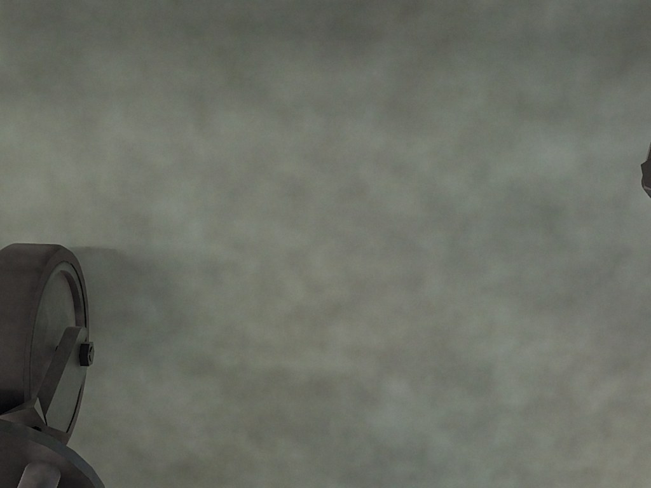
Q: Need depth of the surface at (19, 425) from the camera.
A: Its depth is about 16.5 inches.
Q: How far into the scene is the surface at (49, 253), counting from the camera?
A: Around 23.0 inches.
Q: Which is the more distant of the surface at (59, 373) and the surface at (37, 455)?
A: The more distant is the surface at (59, 373).
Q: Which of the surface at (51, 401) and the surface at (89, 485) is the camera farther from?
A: It's the surface at (51, 401).
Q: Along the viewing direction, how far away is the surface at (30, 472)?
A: About 16.4 inches.
